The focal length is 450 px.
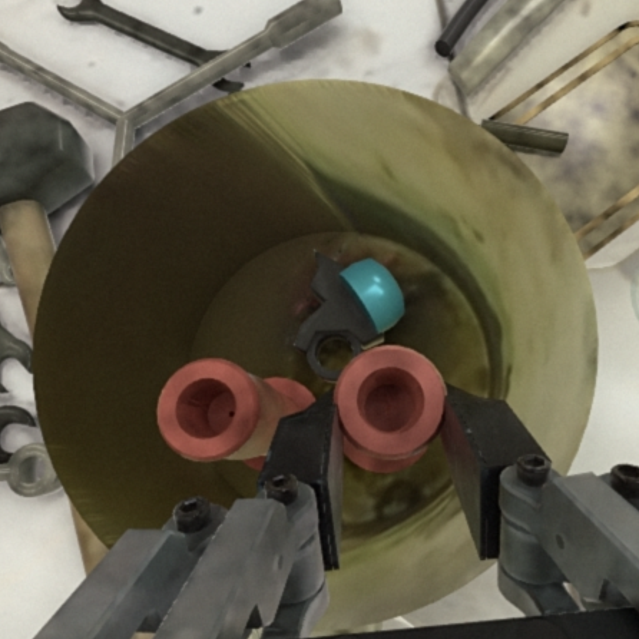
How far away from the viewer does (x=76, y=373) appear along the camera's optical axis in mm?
152

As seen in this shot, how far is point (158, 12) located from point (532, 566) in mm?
336

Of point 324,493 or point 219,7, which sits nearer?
point 324,493

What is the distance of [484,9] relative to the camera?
26.5cm

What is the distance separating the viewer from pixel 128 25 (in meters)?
0.284

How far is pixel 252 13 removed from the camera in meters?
0.283

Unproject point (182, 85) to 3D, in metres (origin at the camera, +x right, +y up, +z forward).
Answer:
(-0.069, 0.120, 0.256)

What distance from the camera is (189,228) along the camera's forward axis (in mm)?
190

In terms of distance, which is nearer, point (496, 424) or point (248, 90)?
point (496, 424)

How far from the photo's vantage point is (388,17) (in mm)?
271

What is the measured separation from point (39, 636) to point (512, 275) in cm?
16.4

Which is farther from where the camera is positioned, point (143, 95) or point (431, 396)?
point (143, 95)

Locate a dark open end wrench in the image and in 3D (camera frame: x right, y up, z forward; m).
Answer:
(164, 40), at (-0.084, 0.153, 0.278)

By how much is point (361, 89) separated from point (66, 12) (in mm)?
231

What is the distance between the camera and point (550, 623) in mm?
40

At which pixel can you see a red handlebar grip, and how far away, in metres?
[391,400], 0.128 metres

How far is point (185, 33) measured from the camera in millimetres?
284

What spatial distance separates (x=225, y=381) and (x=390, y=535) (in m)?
0.093

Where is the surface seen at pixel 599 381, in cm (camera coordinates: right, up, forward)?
(13.4, -3.0, 19.8)
